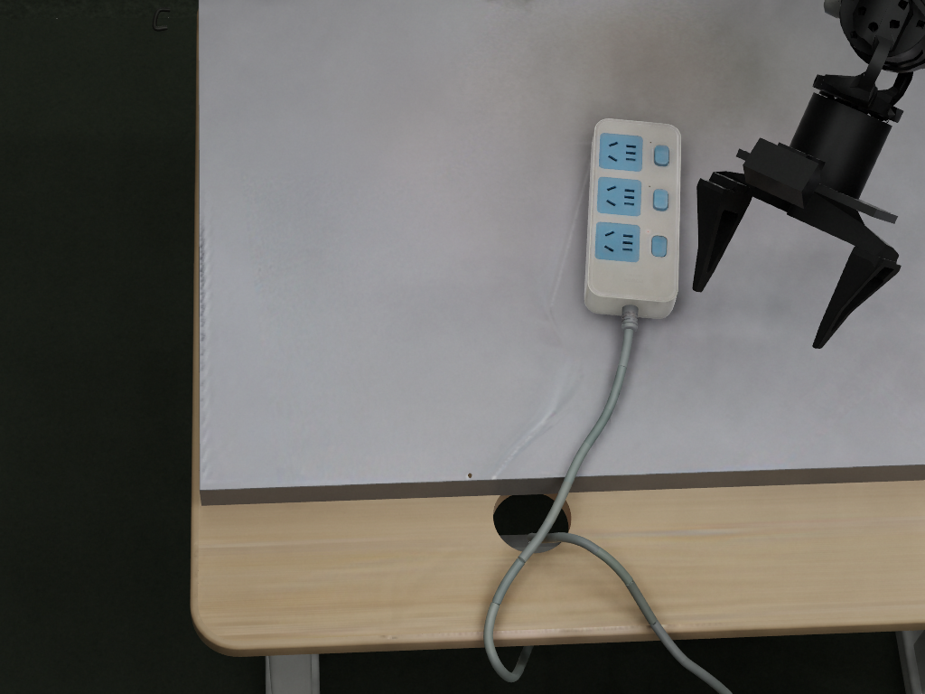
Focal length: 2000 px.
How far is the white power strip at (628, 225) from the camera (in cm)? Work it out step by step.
Physical size ≈ 7.1 cm
Edge pixels: (588, 223), (679, 228)
Size in the image = sqrt((679 - 588)^2 + (228 - 223)^2) = 91 px
Depth = focal length * physical size / size in the image = 2000 * 7.1 / 91 = 156.0 cm
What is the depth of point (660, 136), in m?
1.602
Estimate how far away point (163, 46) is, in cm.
248.4
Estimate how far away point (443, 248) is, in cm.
157.6
